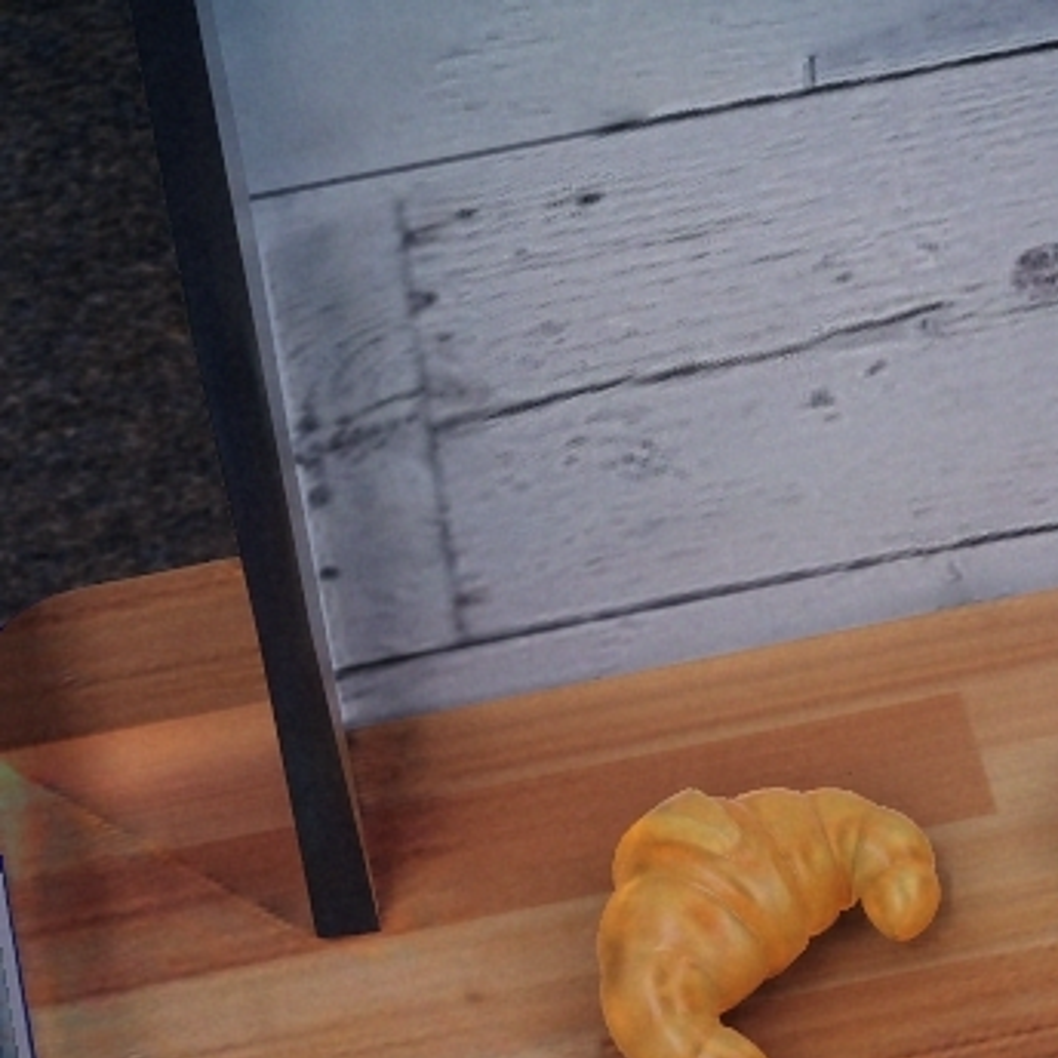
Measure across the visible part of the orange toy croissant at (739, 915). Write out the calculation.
Actual size ≈ 5.8 cm
Edge pixels: (613, 1039), (861, 796)
Apparent size = √((861 - 613)² + (1039 - 796)²) = 347 px
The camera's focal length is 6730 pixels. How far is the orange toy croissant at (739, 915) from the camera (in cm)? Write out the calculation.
Distance = focal length · actual size / apparent size = 6730 · 5.8 / 347 = 112.5 cm
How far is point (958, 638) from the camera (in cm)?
112.9
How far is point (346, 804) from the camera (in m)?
1.07
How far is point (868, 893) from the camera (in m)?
1.08
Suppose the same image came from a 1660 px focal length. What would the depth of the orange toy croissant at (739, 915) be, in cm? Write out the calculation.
Distance = focal length · actual size / apparent size = 1660 · 5.8 / 347 = 27.7 cm
